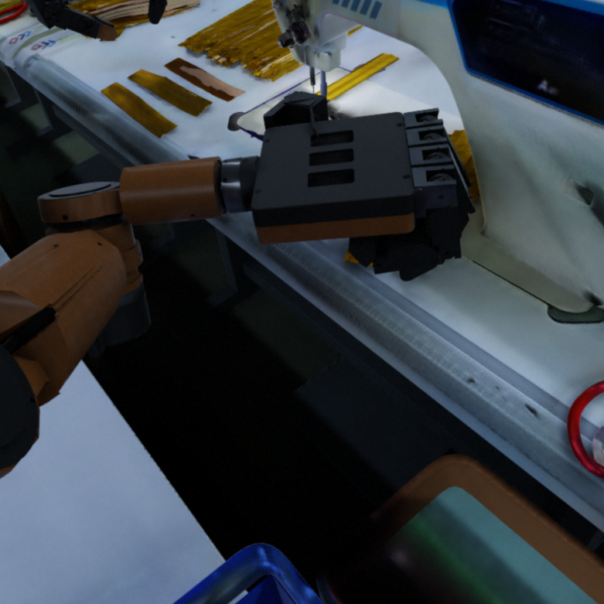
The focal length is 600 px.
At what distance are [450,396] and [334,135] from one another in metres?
0.24

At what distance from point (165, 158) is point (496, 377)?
0.50m

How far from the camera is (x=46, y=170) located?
2161mm

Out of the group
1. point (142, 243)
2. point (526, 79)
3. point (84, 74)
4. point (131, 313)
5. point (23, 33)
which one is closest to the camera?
point (526, 79)

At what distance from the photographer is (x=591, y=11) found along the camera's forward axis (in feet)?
1.38

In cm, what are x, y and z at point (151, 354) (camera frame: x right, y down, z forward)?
(-39.1, 13.7, 151.5)

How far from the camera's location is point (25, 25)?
45.92 inches

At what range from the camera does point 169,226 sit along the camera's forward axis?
1.75 metres

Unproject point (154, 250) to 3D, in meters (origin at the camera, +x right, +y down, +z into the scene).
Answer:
(-0.440, -0.151, 1.733)

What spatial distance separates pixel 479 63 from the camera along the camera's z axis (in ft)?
1.62

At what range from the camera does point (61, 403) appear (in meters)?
0.89

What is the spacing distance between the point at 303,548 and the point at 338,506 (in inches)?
4.35

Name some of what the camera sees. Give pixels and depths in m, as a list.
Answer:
- white sewing machine (561, 47): 0.443 m
- reddish-brown fabric strip (228, 90): 0.867 m

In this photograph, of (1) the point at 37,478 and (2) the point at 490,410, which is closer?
(2) the point at 490,410

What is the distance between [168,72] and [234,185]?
0.55 m

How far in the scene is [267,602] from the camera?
0.59m

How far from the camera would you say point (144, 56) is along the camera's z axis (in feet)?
3.23

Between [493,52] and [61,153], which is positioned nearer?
[493,52]
